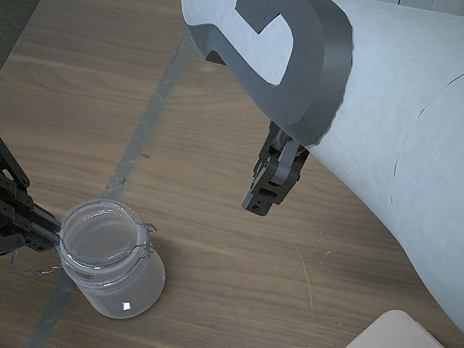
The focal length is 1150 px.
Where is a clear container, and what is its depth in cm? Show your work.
Pixel: (96, 232)
Opposite edges: (78, 288), (123, 203)
Size in the image = sqrt((123 - 78)^2 + (288 - 203)^2) = 96 px
True size ≈ 9.1 cm
Depth = focal length * true size / size in the image = 1150 * 9.1 / 96 = 109.0 cm
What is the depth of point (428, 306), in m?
1.001
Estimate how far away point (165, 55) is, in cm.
125.4
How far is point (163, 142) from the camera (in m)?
1.191
